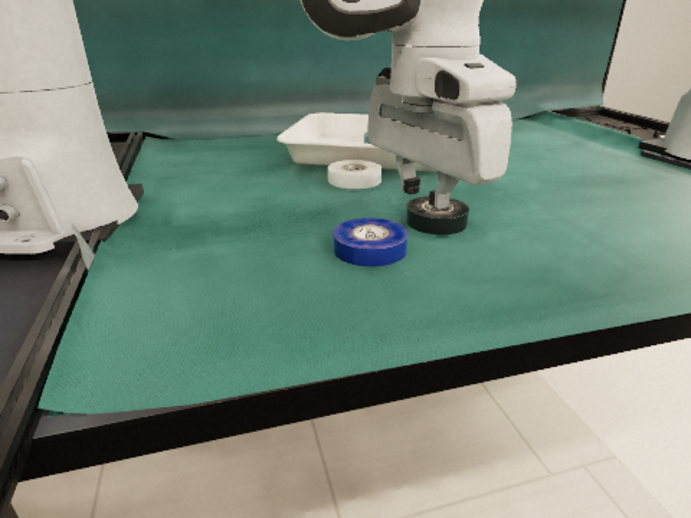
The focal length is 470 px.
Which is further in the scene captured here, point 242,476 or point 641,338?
point 242,476

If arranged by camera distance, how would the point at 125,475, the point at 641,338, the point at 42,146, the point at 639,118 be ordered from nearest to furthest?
the point at 641,338
the point at 42,146
the point at 639,118
the point at 125,475

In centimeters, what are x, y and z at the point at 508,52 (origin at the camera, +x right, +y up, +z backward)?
(35.3, 44.5, -100.4)

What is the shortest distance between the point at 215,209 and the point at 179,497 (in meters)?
0.776

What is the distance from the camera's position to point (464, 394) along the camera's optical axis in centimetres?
131.1

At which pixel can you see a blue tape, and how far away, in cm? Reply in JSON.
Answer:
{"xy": [349, 246], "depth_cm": 44.6}

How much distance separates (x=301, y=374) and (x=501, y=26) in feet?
3.071

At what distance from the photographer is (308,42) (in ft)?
2.924

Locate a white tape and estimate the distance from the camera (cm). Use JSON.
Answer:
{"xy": [364, 171], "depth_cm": 65.0}

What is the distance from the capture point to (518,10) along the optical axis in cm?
96.9

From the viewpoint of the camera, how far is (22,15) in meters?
0.406

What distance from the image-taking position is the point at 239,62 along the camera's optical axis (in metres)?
0.875

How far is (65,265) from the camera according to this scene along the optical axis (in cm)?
42.1

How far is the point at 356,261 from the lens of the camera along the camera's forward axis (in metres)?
0.450

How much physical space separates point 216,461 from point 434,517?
51.6cm

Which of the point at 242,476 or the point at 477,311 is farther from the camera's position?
the point at 242,476

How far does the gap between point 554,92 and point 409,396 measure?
979 millimetres

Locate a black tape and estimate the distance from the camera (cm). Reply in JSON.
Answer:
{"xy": [457, 217], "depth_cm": 50.7}

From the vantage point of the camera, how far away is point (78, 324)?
353 mm

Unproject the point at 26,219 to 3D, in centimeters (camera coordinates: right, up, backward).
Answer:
(-31.1, 3.9, -46.7)
